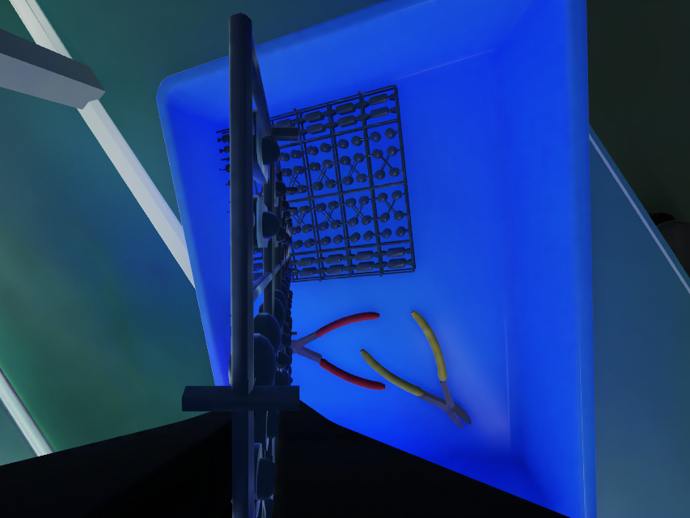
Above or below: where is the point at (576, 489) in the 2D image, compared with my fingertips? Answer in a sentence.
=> The point at (576, 489) appears below the fingertips in the 2D image.
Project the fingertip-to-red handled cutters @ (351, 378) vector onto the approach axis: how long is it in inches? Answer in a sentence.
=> The red handled cutters @ (351, 378) lie ahead of the gripper tips, along the gripper axis, by 10.5 in.
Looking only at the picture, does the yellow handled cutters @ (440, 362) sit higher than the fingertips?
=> Yes.
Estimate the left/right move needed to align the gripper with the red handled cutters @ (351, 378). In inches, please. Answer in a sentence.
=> The lateral offset of the red handled cutters @ (351, 378) from the gripper fingertips is 2.5 in right.
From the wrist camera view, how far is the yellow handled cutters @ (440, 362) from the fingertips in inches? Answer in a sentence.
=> From the fingertips, the distance to the yellow handled cutters @ (440, 362) comes to 11.4 in.
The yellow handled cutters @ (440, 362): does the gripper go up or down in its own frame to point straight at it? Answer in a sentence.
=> To aim directly at the yellow handled cutters @ (440, 362), the end effector must shift, in its own frame, down.
